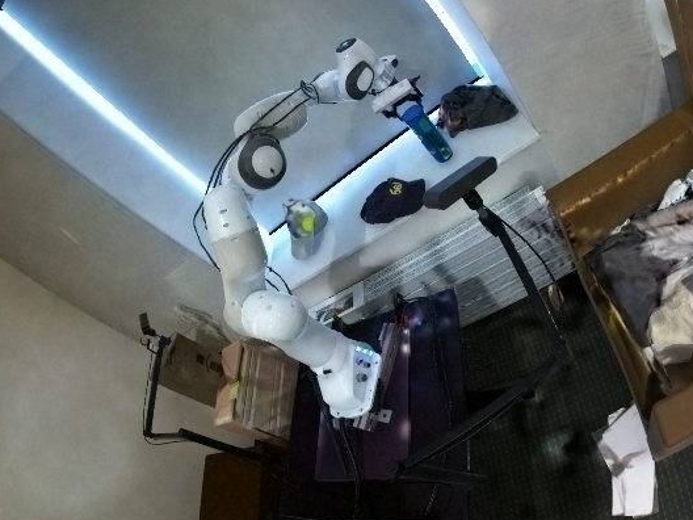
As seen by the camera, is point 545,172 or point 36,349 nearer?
point 545,172

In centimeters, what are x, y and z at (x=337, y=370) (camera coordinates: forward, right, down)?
(92.4, -2.1, 27.6)

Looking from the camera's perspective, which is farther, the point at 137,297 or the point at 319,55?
the point at 137,297

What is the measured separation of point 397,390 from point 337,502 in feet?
1.147

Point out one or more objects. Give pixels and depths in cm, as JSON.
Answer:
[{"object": "paper", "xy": [641, 487], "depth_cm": 87.6}, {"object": "navy blue cap", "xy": [402, 198], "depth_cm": 126.5}, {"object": "blue can", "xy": [428, 130], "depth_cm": 117.9}, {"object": "grey cap", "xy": [295, 217], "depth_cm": 165.1}]

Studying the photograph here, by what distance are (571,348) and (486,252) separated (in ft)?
1.966

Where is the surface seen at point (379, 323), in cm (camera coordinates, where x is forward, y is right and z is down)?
(114.7, 10.2, 19.4)

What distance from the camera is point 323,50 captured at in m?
1.221

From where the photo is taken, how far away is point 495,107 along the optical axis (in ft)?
3.936

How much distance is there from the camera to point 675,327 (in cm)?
63.3

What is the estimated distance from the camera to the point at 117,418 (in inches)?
62.09

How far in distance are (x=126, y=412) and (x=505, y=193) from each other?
6.581 feet

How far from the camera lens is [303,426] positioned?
1118 mm

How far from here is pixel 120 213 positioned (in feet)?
4.020

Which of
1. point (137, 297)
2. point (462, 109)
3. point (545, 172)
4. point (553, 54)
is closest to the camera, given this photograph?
point (553, 54)

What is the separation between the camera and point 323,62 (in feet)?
4.112

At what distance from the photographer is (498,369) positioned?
154.8 centimetres

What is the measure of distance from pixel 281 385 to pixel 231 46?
146.8 centimetres
